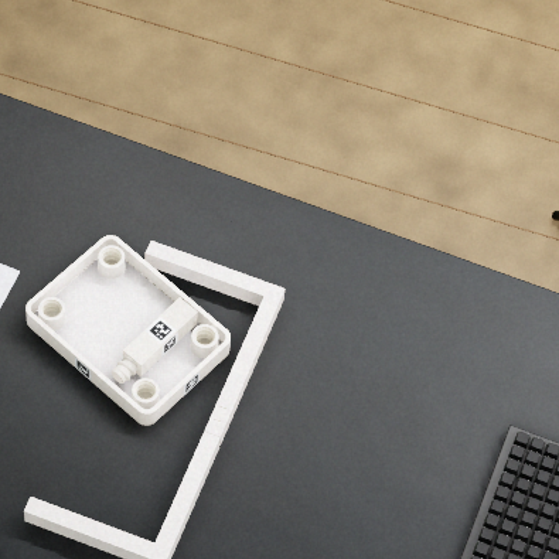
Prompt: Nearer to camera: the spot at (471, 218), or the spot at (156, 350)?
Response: The spot at (156, 350).

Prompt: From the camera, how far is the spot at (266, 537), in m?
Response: 2.41 meters.

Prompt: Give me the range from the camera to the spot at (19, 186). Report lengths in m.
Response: 2.62 meters.

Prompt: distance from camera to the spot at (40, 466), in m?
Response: 2.43 meters.

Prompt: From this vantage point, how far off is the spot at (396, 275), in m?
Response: 2.59 meters.

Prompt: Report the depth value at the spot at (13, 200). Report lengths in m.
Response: 2.61 meters.

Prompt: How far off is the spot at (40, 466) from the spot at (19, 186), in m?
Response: 0.39 meters.

